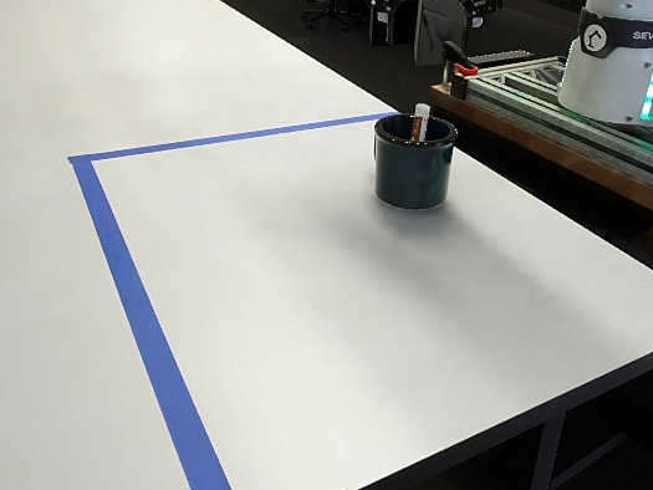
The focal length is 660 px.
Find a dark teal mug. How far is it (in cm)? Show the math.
Pixel: (407, 168)
Edge pixels: (374, 159), (451, 163)
Size in pixels = sqrt((451 - 374)^2 + (163 - 159)^2) = 77 px
Real size: about 9.6 cm
Depth = focal length * real size / size in pixels = 660 * 9.6 / 77 = 82.3 cm
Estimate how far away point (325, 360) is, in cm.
56.4
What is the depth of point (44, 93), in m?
1.10
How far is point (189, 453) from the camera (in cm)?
46.7
